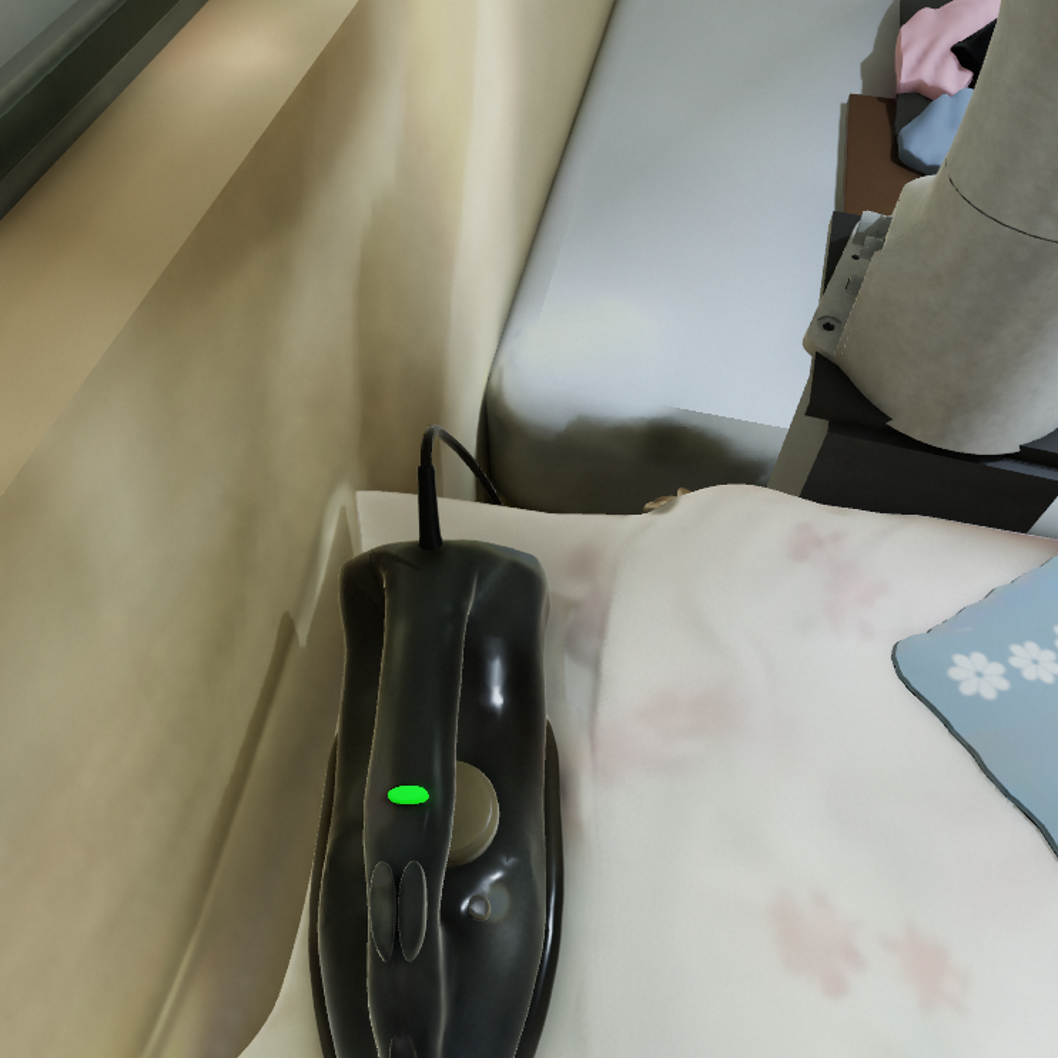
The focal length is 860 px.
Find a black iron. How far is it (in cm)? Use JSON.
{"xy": [418, 1003], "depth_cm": 30.2}
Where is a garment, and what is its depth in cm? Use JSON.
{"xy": [930, 52], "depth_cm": 115.7}
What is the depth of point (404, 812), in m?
0.321
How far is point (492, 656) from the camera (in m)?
0.421
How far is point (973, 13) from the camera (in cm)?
116.4
